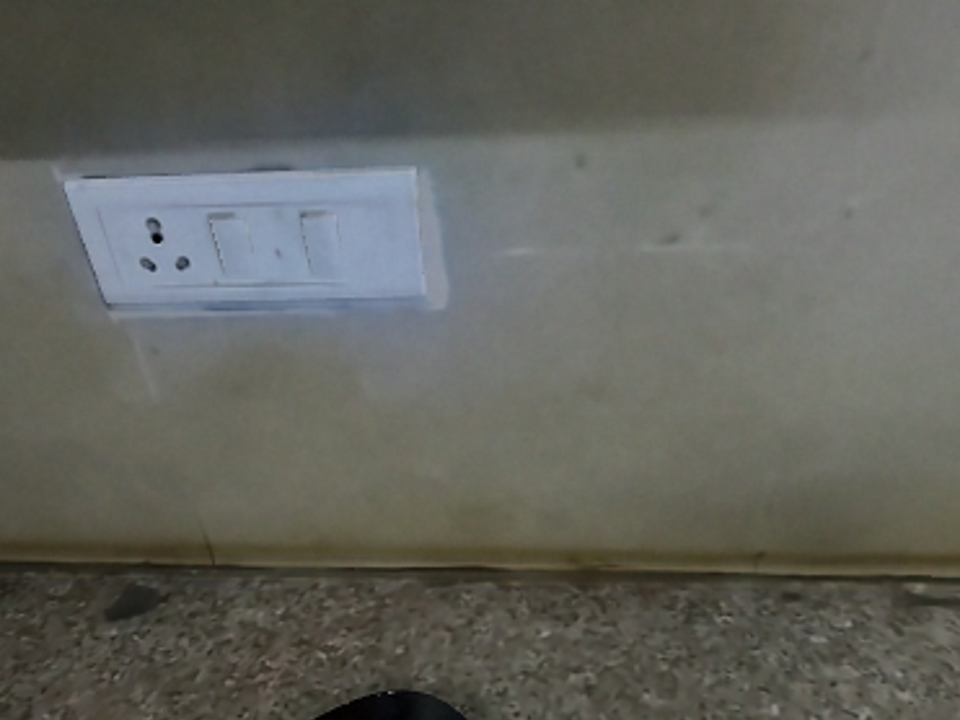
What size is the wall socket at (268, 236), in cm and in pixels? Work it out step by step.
Actual size ~ 21.3 cm
Edge pixels: (85, 244), (421, 230)
Size in pixels = sqrt((421 - 85)**2 + (244 - 230)**2) = 336 px
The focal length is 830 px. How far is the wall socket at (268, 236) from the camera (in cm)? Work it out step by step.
Distance = focal length * actual size / size in pixels = 830 * 21.3 / 336 = 52.6 cm
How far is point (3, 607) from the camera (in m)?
0.710
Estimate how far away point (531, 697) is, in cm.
60.4
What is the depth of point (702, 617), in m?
0.647
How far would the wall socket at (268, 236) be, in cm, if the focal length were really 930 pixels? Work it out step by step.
Distance = focal length * actual size / size in pixels = 930 * 21.3 / 336 = 59.0 cm
